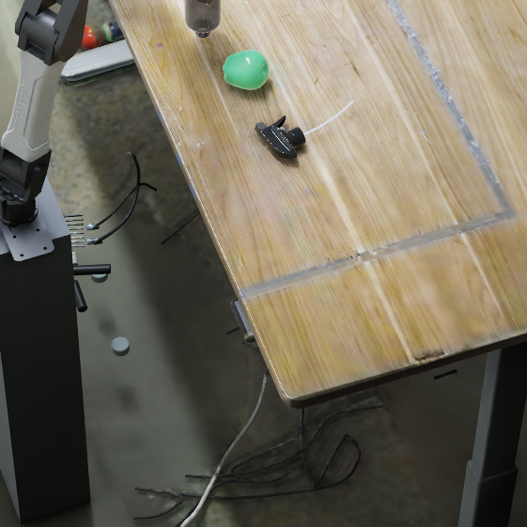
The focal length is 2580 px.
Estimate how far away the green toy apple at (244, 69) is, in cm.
443.1
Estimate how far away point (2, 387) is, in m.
4.577
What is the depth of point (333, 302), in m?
4.209
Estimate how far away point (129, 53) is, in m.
5.613
